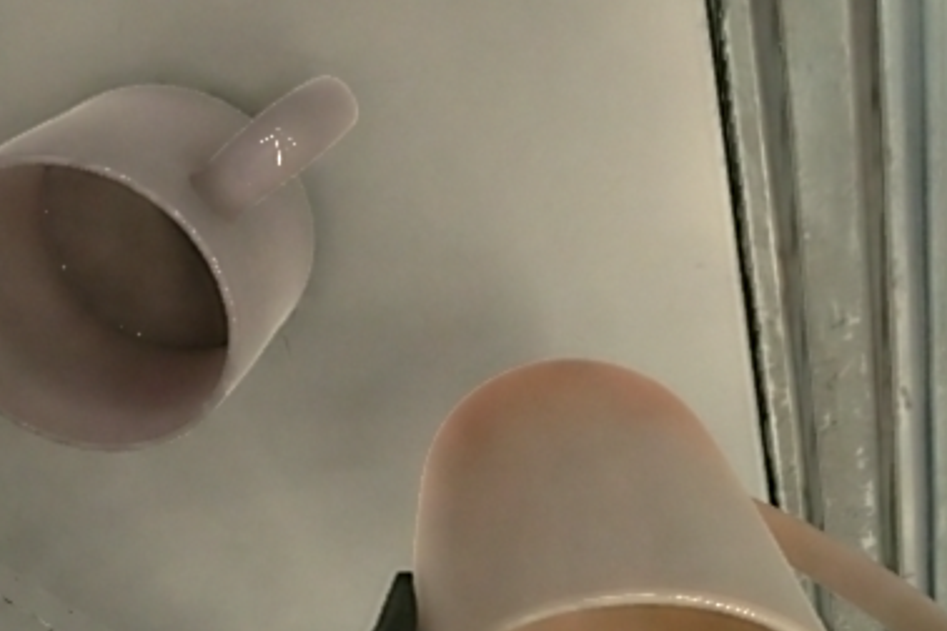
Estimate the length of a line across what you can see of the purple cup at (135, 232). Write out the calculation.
Real span ≈ 11.3 cm
Edges: (128, 87), (147, 447)
Span in the image = √((147 − 128)² + (447 − 87)²) = 361 px
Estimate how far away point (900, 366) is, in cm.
28.5
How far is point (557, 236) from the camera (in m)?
0.272
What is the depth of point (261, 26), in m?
0.246
